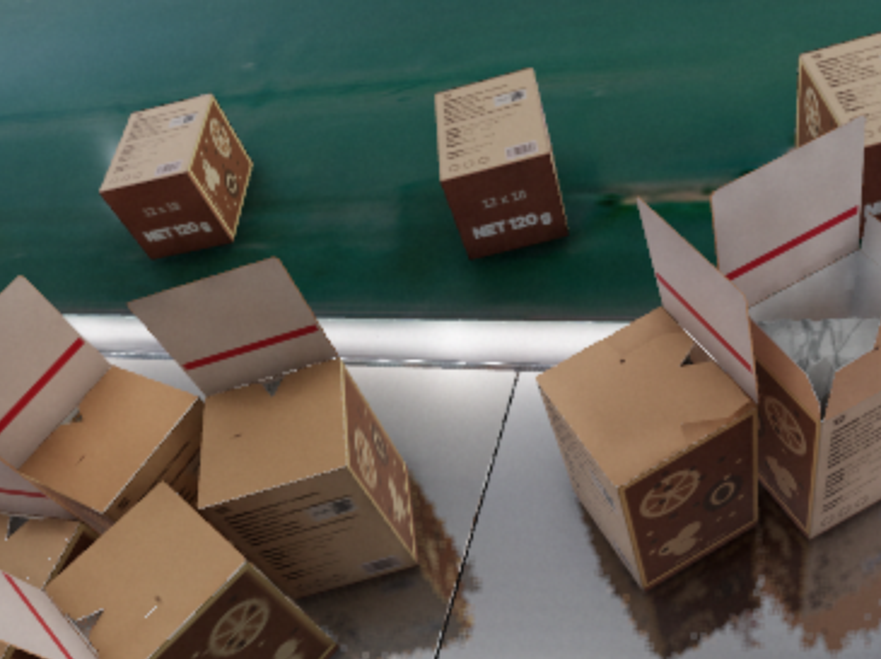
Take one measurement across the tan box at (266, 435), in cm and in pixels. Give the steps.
True size ≈ 8.6 cm
Endpoints: (200, 459), (366, 401)
Size in the image = √((366 - 200)² + (459 - 401)²) = 176 px
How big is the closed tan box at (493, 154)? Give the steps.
True size ≈ 12.4 cm
Endpoints: (475, 82), (517, 248)
Size in the image = √((517 - 475)² + (248 - 82)²) = 171 px
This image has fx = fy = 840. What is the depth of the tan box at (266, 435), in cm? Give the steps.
Distance from the camera = focal length · true size / size in the image = 840 · 8.6 / 176 = 41.0 cm
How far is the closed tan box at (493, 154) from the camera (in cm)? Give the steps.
Distance from the camera = focal length · true size / size in the image = 840 · 12.4 / 171 = 60.9 cm
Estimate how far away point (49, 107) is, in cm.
89.3
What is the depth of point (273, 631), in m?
0.398
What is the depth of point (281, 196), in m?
0.700
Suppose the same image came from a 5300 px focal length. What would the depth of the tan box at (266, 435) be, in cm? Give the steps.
Distance from the camera = focal length · true size / size in the image = 5300 · 8.6 / 176 = 259.0 cm
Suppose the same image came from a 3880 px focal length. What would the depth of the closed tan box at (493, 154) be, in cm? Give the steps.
Distance from the camera = focal length · true size / size in the image = 3880 · 12.4 / 171 = 281.4 cm
